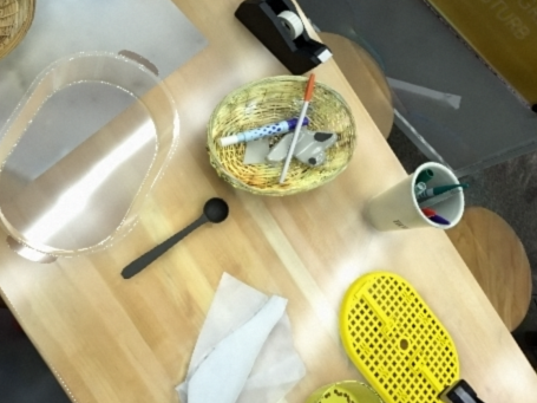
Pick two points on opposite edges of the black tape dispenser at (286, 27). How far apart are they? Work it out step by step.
Physical span ≈ 7.2 cm
Opposite edges: (266, 48), (299, 16)
Span in pixels = √((299 - 266)² + (48 - 16)²) = 46 px
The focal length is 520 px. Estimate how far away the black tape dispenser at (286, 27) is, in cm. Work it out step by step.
Depth = focal length × physical span / span in pixels = 520 × 7.2 / 46 = 81.4 cm
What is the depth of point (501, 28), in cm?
138.7
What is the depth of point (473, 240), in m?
1.319
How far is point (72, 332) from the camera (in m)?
0.603
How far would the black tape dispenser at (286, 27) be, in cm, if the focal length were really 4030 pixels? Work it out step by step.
Depth = focal length × physical span / span in pixels = 4030 × 7.2 / 46 = 630.8 cm
